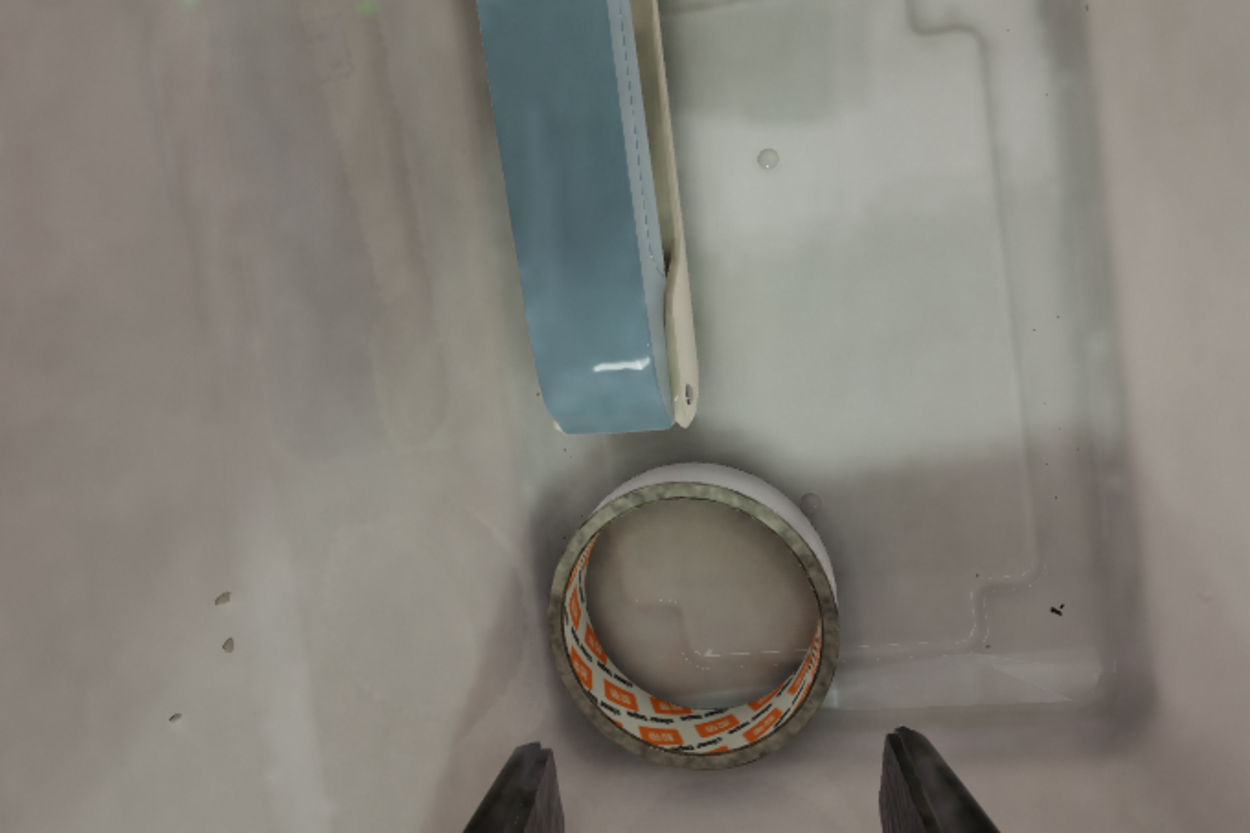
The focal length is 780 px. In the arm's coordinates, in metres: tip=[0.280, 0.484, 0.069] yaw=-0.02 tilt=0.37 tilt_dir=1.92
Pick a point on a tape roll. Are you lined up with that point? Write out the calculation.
Tape roll: at (581, 662)
Where the gripper would land: (773, 457)
Offset right in the image ≈ -0.061 m
Offset up in the image ≈ -0.062 m
Image right, in the arm's axes = (cos(yaw), sin(yaw)) = (cos(-0.02), sin(-0.02)) = (1.000, -0.020)
Image up, in the arm's axes = (-sin(yaw), cos(yaw)) = (0.020, 1.000)
Move = offset right × image right + offset up × image up = -0.061 × (1.000, -0.020) + (-0.062) × (0.020, 1.000) = (-0.062, -0.061) m
Target = tip + move = (0.280, 0.484) + (-0.062, -0.061) = (0.218, 0.423) m
Distance to move = √((-0.062)² + (-0.061)²) = 0.087 m
Lined up (within 0.02 m)? 0.087 ≥ 0.02, so no
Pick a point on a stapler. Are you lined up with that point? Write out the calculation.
Stapler: at (627, 315)
Where the gripper would land: (773, 457)
Offset right in the image ≈ -0.033 m
Offset up in the image ≈ 0.050 m
Image right, in the arm's axes = (cos(yaw), sin(yaw)) = (cos(-0.02), sin(-0.02)) = (1.000, -0.020)
Image up, in the arm's axes = (-sin(yaw), cos(yaw)) = (0.020, 1.000)
Move = offset right × image right + offset up × image up = -0.033 × (1.000, -0.020) + 0.050 × (0.020, 1.000) = (-0.032, 0.051) m
Target = tip + move = (0.280, 0.484) + (-0.032, 0.051) = (0.248, 0.535) m
Distance to move = √((-0.032)² + 0.051²) = 0.060 m
Lined up (within 0.02 m)? 0.060 ≥ 0.02, so no
